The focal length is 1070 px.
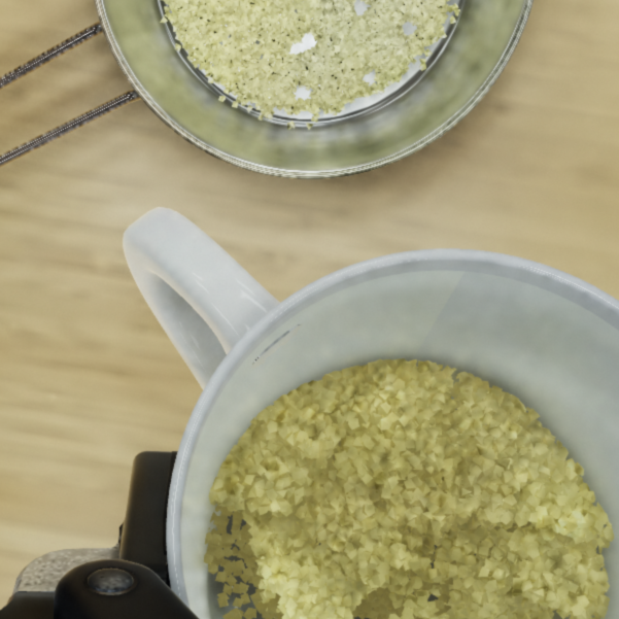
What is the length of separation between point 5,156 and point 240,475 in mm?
162

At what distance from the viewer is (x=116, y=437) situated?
1.092 feet

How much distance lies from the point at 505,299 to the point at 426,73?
17.9 centimetres

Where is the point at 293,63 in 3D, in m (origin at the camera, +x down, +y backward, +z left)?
(-0.071, -0.312, 0.005)

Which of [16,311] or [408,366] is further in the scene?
[16,311]

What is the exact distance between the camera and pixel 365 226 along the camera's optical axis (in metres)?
0.324

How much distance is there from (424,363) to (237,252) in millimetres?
156

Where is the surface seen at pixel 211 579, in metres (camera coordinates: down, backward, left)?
(0.050, -0.197, 0.018)

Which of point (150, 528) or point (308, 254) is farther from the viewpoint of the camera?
point (308, 254)

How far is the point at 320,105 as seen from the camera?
0.315m

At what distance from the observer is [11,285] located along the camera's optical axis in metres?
0.325

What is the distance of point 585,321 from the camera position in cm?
14.6

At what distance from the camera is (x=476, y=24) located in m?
0.307

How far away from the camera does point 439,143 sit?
0.320 metres

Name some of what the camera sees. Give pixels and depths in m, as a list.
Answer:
- silver metal pan (134, 20): 0.300 m

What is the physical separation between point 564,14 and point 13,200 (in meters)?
0.171

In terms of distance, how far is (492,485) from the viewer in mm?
172

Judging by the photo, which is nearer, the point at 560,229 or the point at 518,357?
the point at 518,357
